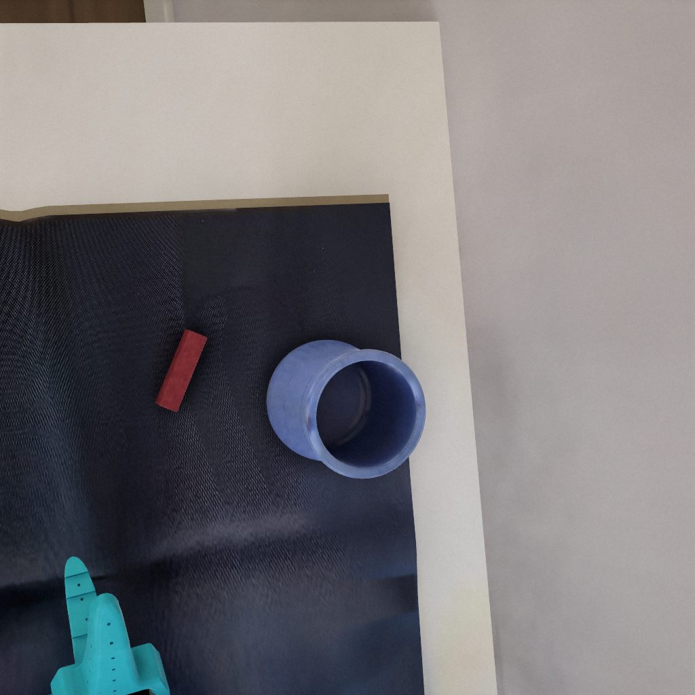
**Is it the point at 691,444 or the point at 49,470 that's closer to the camera? Use a full sentence.**
Between the point at 691,444 and the point at 49,470, the one more in the foreground is the point at 691,444.

**distance camera the red block @ 170,385
Give it in inches. Tell me briefly.**
The red block @ 170,385 is at a depth of 23.8 inches.

**From where this photo was taken, how far away is the blue pot @ 323,382, in inches? Use a full sentence.**
In this image, the depth of the blue pot @ 323,382 is roughly 22.5 inches.

**What is the distance between the camera and the point at 373,341, in inches? Tell me briefly.**
The point at 373,341 sits 26.0 inches from the camera.

**Can you tell how far the point at 655,3 is from the camera, in inches? Use a full sentence.**
The camera is separated from the point at 655,3 by 18.8 inches.

**How far is the point at 504,144 from where the picture was taken, in inches? Use a full sentence.**
Along the camera's viewing axis, the point at 504,144 is 24.0 inches out.

